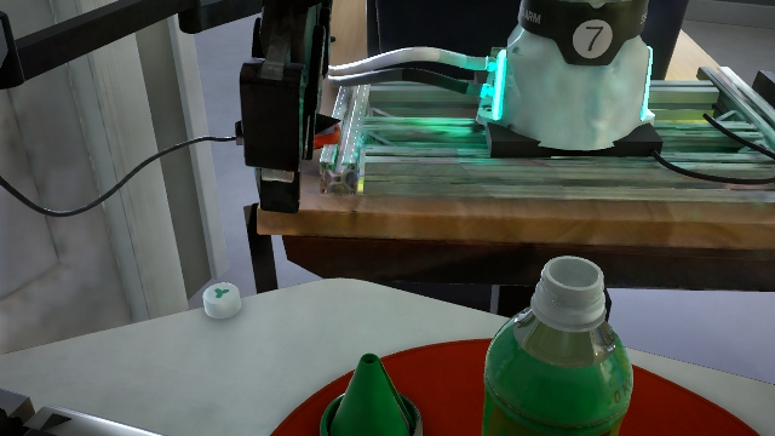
[request] Is the small white bottle cap's width bigger than 1 cm? Return a boolean.
[reply] true
[request] Estimate the camera's range to the green bottle.
[reply] 30.6 cm
[request] Find the distance between the small white bottle cap and the camera.
[reply] 60.4 cm
